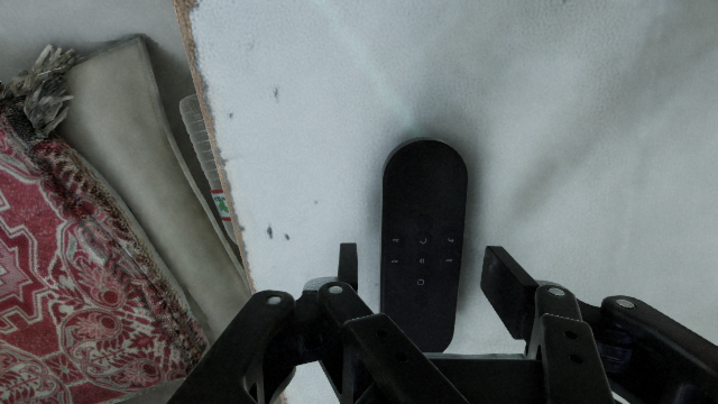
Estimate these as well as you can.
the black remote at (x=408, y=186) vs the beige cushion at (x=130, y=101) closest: the black remote
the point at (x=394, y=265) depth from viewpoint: 7 inches
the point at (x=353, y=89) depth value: 6 inches
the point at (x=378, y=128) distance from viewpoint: 6 inches
